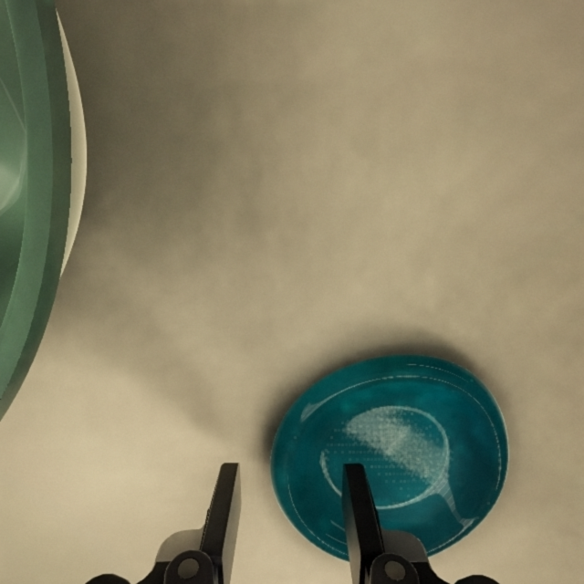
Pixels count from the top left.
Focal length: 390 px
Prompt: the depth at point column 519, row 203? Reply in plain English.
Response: It's roughly 14.1 cm from the lens.

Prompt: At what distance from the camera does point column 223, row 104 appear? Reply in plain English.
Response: Close to 12.8 cm.

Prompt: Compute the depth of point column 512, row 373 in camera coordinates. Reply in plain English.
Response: Roughly 16.0 cm from the viewpoint.

